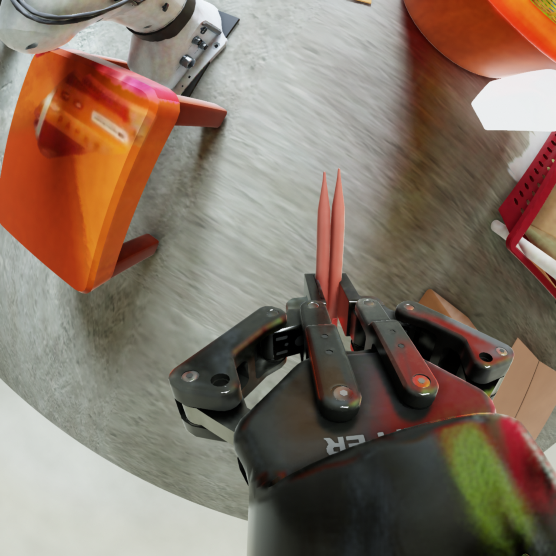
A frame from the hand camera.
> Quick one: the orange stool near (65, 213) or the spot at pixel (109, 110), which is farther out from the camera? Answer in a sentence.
The orange stool near (65, 213) is more distant.
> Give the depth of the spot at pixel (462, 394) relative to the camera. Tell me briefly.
Somewhere near 74mm.
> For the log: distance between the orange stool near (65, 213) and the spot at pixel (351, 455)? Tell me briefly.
444mm or so.
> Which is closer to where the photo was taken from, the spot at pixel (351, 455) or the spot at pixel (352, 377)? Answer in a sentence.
That would be the spot at pixel (351, 455).
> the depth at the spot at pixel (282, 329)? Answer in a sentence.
I'd estimate 120mm.
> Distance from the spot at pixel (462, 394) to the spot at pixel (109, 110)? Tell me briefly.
Roughly 400mm.
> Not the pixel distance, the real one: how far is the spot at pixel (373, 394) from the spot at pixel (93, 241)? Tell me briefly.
approx 396mm
